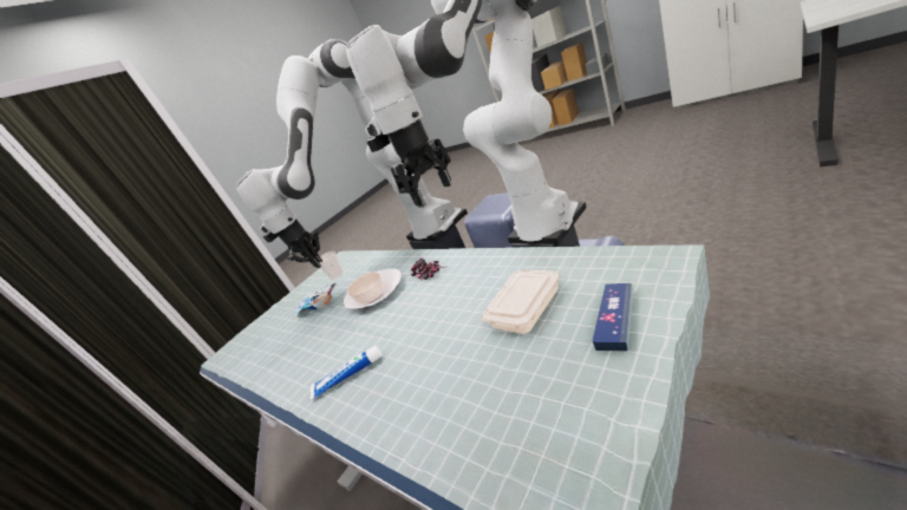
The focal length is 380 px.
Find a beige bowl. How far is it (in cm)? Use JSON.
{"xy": [364, 286], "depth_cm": 126.2}
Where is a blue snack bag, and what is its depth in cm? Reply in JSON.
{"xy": [313, 305], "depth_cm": 128.7}
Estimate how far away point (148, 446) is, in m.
1.20
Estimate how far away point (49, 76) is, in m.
1.46
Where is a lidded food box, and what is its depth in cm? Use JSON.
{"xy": [528, 327], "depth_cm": 81.1}
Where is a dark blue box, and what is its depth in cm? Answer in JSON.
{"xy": [620, 301], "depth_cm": 75.5}
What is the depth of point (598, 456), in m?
0.55
